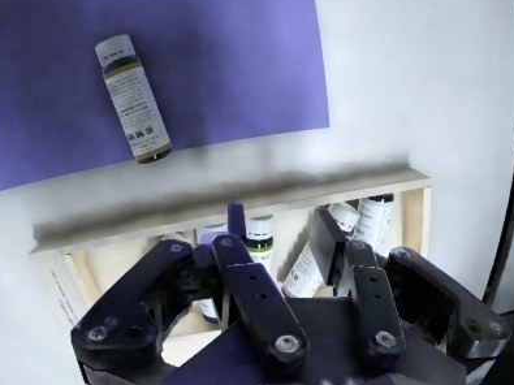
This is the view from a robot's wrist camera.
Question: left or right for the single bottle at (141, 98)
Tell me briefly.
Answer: Left!

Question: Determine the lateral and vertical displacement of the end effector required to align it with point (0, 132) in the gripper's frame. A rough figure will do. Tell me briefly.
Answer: Move the gripper 19cm left and 4cm up.

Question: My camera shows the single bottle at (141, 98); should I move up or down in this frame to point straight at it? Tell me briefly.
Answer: Up, toward the single bottle at (141, 98).

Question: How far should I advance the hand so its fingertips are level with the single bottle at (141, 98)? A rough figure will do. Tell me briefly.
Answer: Roughly 4cm ahead of the tips.

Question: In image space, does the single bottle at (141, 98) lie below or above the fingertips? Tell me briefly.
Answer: In the image, the single bottle at (141, 98) is above the fingertips.

